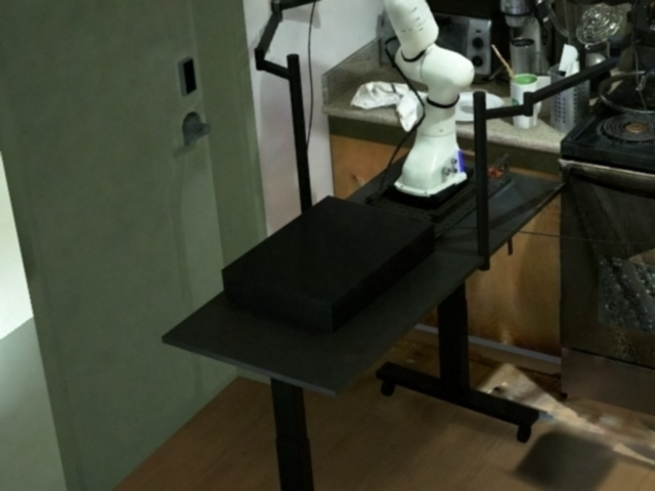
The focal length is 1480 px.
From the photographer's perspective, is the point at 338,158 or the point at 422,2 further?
the point at 338,158

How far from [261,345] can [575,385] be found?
4.508ft

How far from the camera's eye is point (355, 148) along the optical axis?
4.830 meters

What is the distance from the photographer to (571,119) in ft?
14.546

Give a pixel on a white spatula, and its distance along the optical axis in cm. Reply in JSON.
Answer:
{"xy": [570, 50], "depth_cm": 444.7}

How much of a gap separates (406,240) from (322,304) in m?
0.359

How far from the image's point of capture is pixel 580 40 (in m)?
4.473

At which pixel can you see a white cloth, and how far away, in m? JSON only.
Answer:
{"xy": [403, 103], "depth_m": 4.672}

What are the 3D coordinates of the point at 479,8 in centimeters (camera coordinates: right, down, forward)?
(49.8, -77.6, 483.5)

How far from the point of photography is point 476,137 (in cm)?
379.9

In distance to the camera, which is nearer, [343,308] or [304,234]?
[343,308]

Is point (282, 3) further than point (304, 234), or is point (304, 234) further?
point (282, 3)

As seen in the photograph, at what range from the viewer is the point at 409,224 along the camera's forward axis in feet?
13.036

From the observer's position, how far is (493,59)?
4824mm

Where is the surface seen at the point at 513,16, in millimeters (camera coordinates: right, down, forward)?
(588, -724, 4672)

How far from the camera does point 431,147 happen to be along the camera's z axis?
420.8cm

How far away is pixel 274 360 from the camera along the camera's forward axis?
359.3 centimetres

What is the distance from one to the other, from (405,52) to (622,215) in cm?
79.8

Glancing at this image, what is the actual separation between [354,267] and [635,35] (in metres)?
1.037
